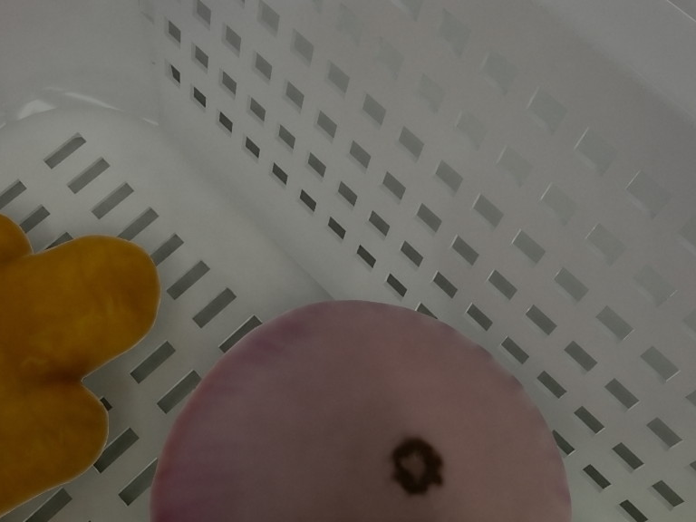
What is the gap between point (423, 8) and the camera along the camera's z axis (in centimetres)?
13.5

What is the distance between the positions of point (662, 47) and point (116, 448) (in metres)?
0.150

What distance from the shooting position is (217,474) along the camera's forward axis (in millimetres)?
138

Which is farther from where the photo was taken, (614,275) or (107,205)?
(107,205)

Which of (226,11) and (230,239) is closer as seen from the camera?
(226,11)

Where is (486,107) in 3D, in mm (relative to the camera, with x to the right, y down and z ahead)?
(23, -25, 137)

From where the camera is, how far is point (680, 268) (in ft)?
0.416

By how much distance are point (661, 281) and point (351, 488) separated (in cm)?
11.8

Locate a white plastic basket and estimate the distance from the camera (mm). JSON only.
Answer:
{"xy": [198, 169], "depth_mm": 222}

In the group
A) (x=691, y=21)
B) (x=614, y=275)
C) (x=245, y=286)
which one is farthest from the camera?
(x=245, y=286)

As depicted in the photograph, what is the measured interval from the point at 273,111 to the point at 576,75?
0.271 ft

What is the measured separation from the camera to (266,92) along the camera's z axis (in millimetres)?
183

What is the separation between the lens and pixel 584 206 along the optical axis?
13.4 cm

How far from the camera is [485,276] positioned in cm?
16.4

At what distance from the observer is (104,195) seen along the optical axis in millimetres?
220

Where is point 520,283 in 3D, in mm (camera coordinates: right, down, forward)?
(32, 4, 157)

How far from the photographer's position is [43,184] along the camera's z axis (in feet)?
0.725

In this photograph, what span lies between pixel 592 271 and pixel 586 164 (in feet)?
0.069
